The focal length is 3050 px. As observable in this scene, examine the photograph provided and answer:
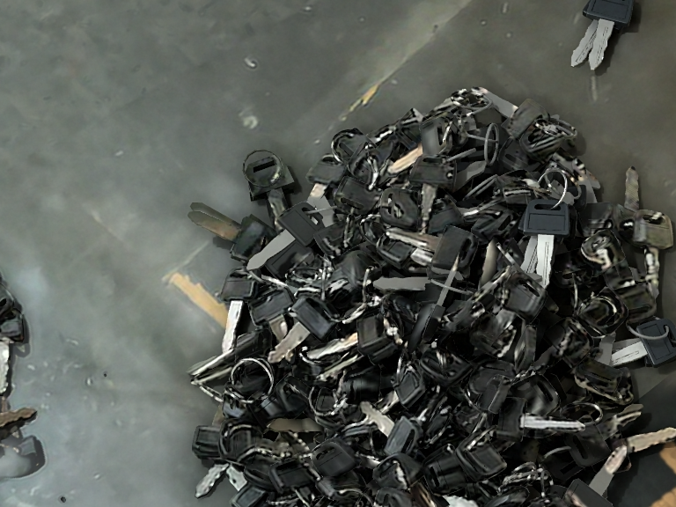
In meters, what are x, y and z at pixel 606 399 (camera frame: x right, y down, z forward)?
(0.151, 0.082, 1.720)

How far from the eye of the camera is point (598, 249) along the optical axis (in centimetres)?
172.7

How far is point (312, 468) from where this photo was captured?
1.69 m

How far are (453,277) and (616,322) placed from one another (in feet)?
0.33

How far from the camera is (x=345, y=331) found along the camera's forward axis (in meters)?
1.71

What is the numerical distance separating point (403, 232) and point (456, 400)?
98mm

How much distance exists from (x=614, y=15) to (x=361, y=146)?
17.5 cm

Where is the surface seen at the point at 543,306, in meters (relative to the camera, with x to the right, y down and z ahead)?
(0.116, 0.030, 1.728)

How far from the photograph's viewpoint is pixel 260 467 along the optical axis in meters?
1.69

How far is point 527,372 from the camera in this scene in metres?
1.70

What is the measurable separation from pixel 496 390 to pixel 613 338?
0.10m

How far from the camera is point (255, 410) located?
1.70 m

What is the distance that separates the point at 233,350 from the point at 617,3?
1.029 feet

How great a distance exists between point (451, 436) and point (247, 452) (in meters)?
0.11

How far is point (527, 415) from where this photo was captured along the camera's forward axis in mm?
1668

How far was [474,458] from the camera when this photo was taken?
5.436 ft

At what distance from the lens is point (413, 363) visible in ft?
5.54

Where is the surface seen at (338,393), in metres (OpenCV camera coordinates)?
(0.000, 0.078, 1.704)
